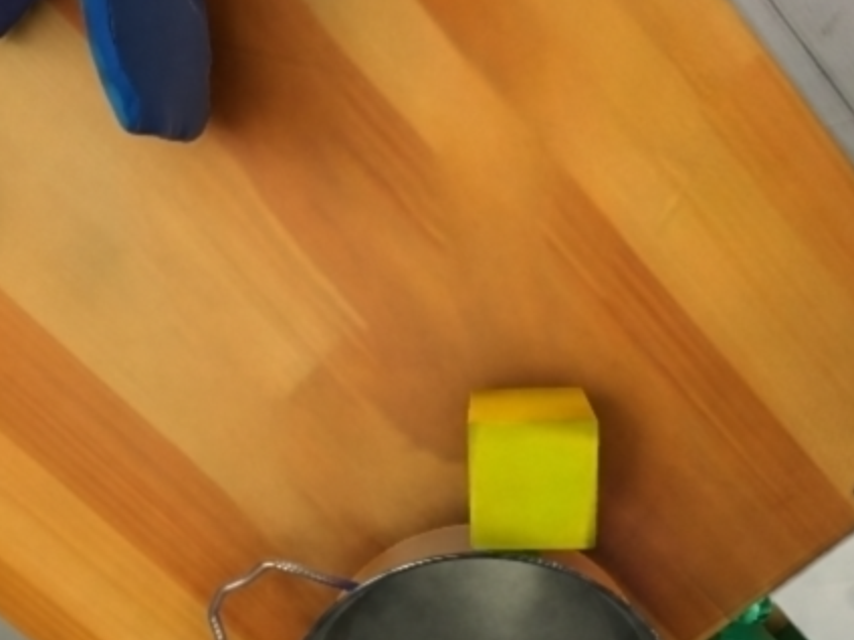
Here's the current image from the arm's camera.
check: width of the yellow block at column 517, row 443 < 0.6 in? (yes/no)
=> No
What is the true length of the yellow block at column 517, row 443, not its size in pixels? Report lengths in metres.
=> 0.040 m
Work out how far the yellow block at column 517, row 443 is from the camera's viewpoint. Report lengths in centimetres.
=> 15.1 cm
